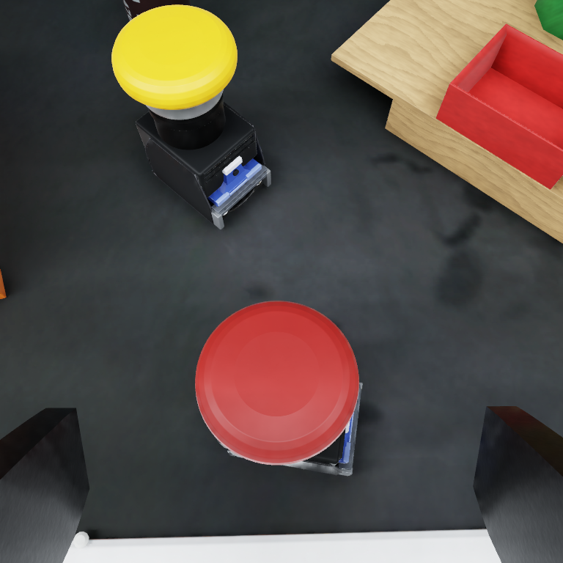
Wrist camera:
1. Which is nearer to the camera, would you say: the red push button at (249, 363) or the yellow push button at (191, 71)?
For the red push button at (249, 363) versus the yellow push button at (191, 71), closer to the camera is the red push button.
2. Who is nearer to the camera, point (497, 112) or point (18, 492)?
Of point (497, 112) and point (18, 492), the shallower in depth is point (18, 492).
3. Looking at this photo, what's the depth of point (473, 424)?
Seen from the camera, point (473, 424) lies at a depth of 18.7 centimeters.
4. Of point (45, 450) and point (251, 306), which has the smaller depth?
Of the two, point (45, 450) and point (251, 306), the one nearest the camera is point (45, 450).
5. Guess how far point (519, 14) is from the lens.
From the viewpoint of this photo, point (519, 14) is 23.4 centimeters away.
6. At what distance from the camera does point (432, 357) appear?
Point (432, 357) appears at a camera distance of 19.7 centimeters.
